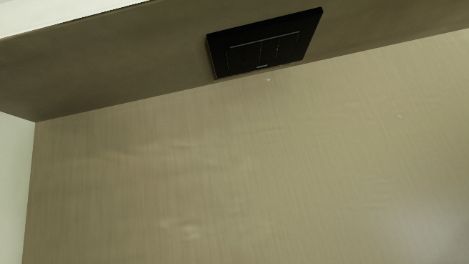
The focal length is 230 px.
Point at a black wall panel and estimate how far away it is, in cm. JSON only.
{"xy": [216, 48], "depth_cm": 26.5}
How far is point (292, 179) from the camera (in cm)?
30.4
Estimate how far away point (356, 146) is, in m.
0.304
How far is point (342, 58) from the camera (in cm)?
34.5
